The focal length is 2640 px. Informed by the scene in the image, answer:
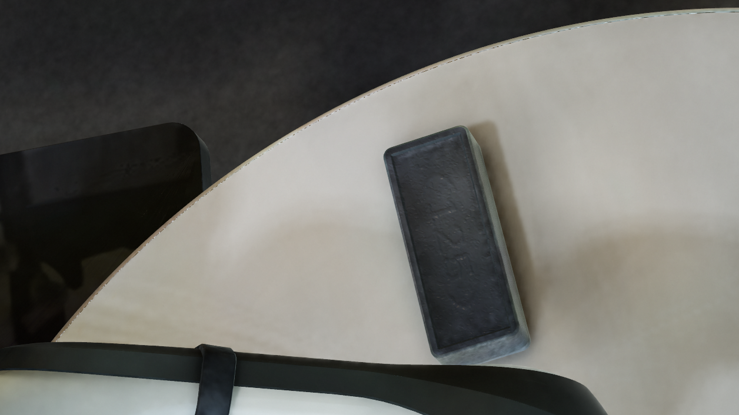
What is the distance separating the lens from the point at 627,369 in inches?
55.61

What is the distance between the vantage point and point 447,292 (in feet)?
4.666

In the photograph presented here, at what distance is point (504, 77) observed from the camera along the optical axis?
148.9 cm

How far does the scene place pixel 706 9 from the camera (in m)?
1.470

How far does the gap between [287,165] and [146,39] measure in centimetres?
135.1

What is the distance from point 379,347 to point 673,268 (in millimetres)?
168

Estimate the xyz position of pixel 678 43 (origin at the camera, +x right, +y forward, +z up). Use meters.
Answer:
(0.172, 1.467, 0.091)

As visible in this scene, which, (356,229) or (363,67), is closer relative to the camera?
(356,229)

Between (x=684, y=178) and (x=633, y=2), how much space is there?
126.7 centimetres

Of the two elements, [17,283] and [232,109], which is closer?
[17,283]

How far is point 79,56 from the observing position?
112.31 inches

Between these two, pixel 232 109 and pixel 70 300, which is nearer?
pixel 70 300

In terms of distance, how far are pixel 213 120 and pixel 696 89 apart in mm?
1369

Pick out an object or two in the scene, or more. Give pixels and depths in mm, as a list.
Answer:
- dark grey block [458,308]: 1417 mm

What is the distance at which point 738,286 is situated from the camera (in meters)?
1.411

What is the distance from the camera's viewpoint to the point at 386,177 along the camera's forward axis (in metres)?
1.489

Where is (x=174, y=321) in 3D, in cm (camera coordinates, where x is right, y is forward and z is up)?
(-11.1, 149.5, -6.5)

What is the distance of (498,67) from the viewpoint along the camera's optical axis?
1.492 meters
